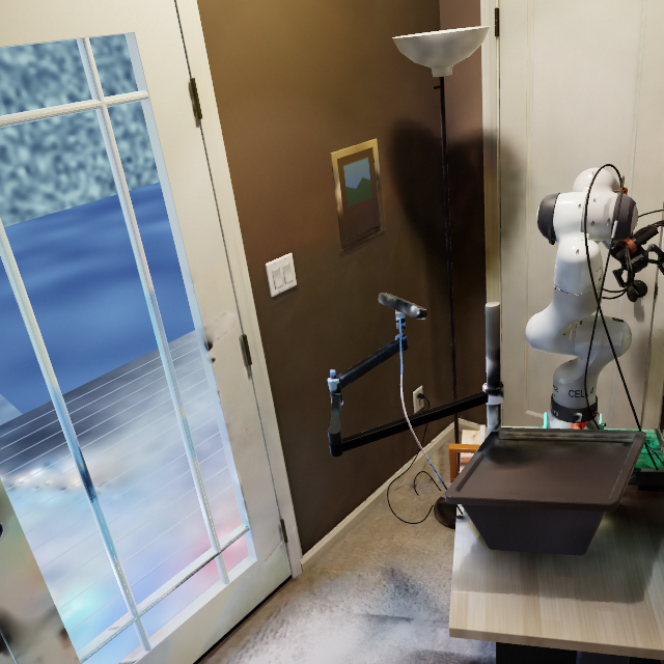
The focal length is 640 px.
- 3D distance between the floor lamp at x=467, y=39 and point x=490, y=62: 2 ft
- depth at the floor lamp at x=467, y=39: 6 ft
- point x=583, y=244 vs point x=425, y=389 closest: point x=583, y=244
